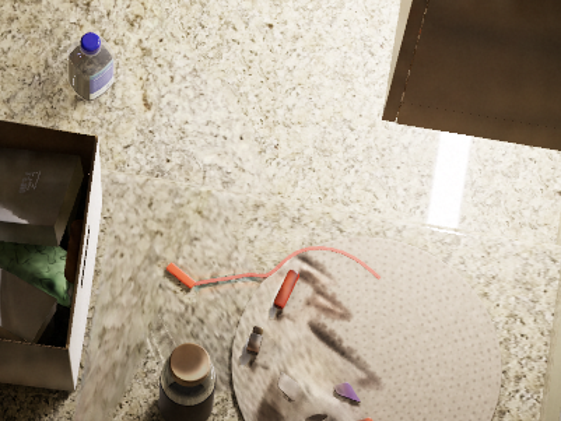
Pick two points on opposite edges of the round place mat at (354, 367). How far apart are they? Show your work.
True size: about 39.7 cm
Edges: (230, 367), (501, 367)
Size in the image = 501 - 230 = 271 px
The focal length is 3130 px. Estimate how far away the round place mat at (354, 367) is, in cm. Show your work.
Distance = focal length * true size / size in the image = 3130 * 39.7 / 271 = 458.5 cm
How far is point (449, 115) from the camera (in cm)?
414.2
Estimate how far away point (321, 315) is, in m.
4.611
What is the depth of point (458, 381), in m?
4.584
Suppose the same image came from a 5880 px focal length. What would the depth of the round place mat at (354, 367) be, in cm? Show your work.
Distance = focal length * true size / size in the image = 5880 * 39.7 / 271 = 861.4 cm
